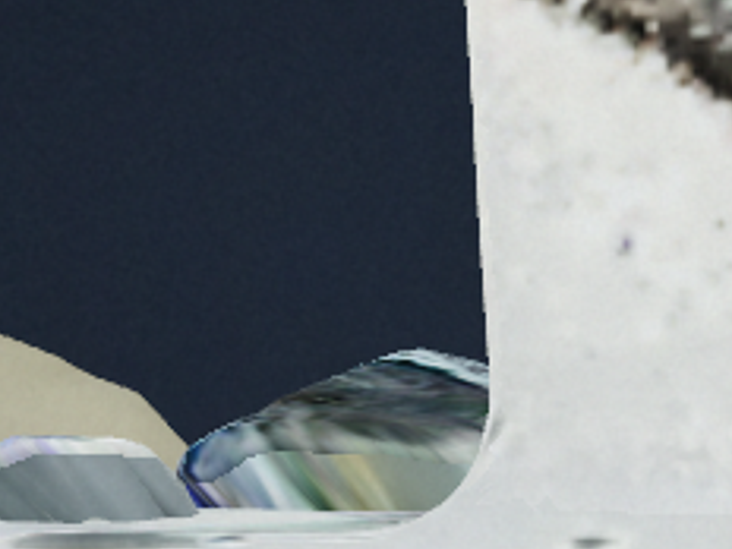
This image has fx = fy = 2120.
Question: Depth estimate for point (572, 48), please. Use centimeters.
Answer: roughly 37.2 cm

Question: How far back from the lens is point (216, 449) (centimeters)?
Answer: roughly 50.7 cm

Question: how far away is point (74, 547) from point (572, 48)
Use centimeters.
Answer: roughly 12.6 cm

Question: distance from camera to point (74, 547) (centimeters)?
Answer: roughly 38.3 cm

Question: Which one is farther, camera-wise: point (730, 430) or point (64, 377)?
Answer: point (64, 377)

